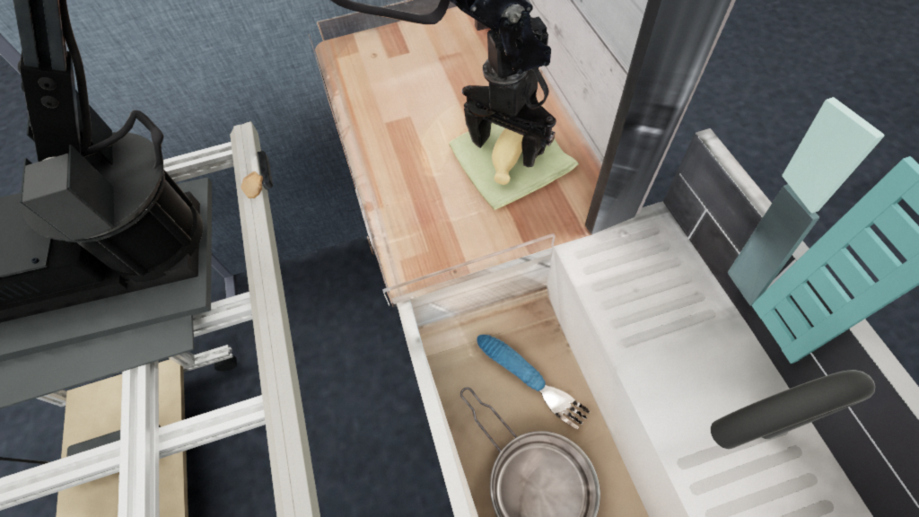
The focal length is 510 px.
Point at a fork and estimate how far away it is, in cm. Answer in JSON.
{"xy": [495, 349], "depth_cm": 53.7}
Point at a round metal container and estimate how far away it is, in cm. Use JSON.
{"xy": [535, 472], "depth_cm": 48.6}
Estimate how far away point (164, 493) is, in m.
0.842
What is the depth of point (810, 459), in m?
0.386
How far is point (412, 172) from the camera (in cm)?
55.1
